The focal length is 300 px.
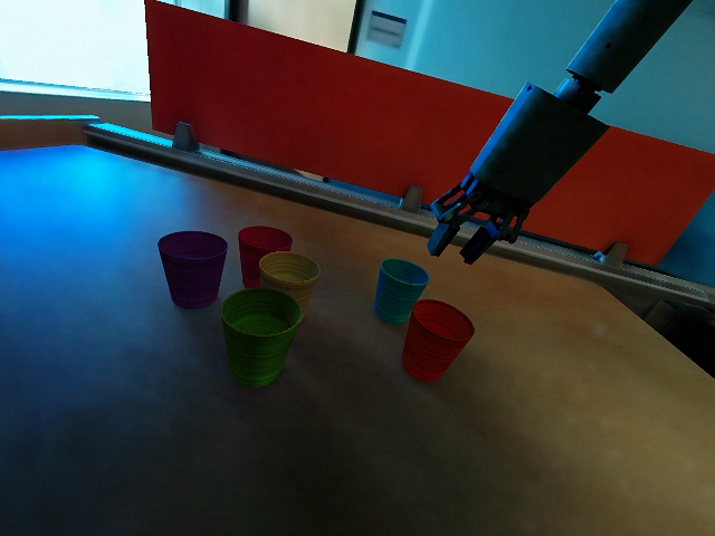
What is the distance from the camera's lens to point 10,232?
44.2 cm

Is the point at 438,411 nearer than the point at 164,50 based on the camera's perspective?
Yes

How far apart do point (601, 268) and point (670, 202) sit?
0.761 ft

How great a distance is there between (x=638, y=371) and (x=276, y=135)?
0.963 metres

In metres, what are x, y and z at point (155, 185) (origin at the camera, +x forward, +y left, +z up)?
(0.728, 0.488, 0.199)

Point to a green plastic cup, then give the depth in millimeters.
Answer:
[266,336], 270 millimeters

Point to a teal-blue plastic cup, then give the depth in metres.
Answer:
(392, 302), 0.444 metres

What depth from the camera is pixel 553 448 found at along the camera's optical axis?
1.114 feet

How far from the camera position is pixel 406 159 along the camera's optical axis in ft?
2.753

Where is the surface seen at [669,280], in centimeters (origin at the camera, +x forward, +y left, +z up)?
(92.0, -95.4, -3.9)

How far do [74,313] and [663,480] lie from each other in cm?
69.1

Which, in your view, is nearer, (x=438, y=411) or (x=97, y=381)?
(x=97, y=381)

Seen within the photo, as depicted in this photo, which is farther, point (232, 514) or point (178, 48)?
point (178, 48)

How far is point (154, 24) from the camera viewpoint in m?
0.763

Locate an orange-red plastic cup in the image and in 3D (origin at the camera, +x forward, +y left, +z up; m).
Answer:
(437,351), at (0.344, -0.091, -0.095)

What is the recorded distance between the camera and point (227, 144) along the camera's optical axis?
876mm

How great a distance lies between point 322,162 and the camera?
34.22 inches

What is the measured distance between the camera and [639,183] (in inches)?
31.59

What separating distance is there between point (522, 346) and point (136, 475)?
52.0cm

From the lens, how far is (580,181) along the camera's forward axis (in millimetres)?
817

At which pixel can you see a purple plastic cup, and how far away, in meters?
[193, 260], 0.348 meters
